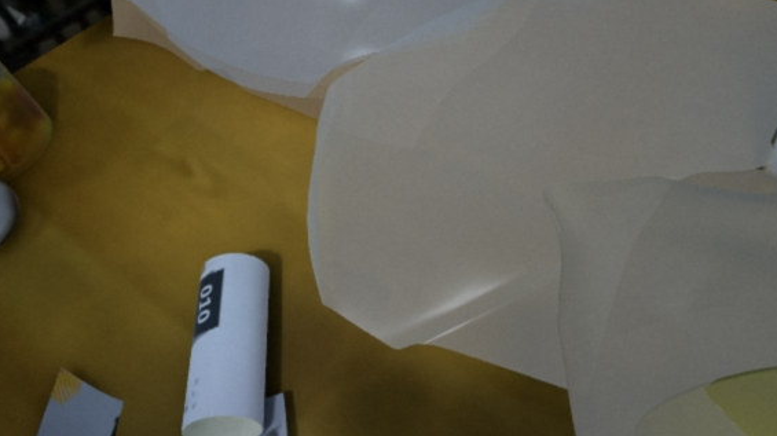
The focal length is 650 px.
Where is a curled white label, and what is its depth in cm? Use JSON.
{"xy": [222, 366], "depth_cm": 27.3}
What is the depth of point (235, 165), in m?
0.39
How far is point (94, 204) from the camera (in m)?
0.39
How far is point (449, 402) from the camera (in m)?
0.29
